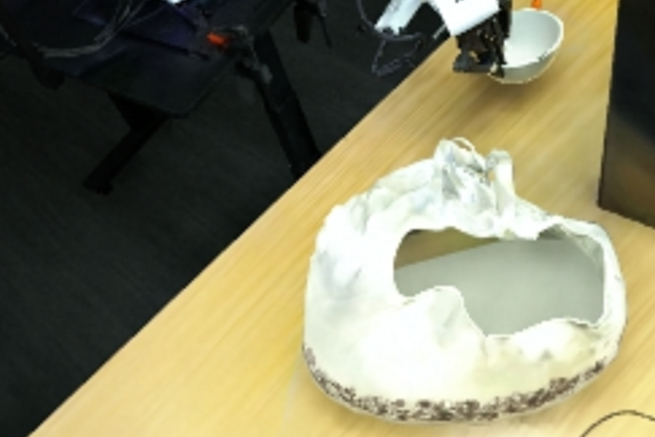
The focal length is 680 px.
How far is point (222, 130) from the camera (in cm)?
233.2
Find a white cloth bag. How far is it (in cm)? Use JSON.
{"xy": [481, 308], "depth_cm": 90.9}
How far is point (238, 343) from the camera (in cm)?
98.9
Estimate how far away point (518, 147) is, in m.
1.026
